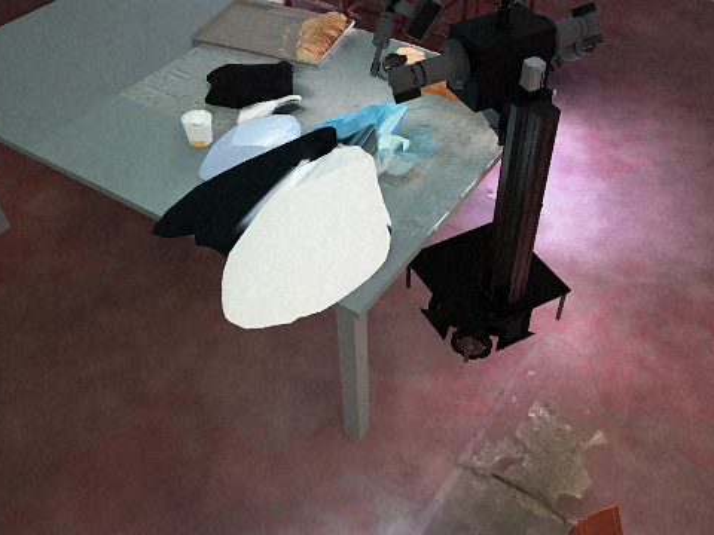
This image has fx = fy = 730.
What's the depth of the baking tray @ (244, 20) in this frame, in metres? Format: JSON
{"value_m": 3.46}
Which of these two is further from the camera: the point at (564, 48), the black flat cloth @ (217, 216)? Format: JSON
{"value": "point at (564, 48)"}
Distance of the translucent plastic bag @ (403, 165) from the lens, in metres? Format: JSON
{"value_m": 2.56}
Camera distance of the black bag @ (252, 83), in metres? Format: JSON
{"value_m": 2.90}
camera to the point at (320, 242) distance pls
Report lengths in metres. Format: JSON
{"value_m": 2.20}
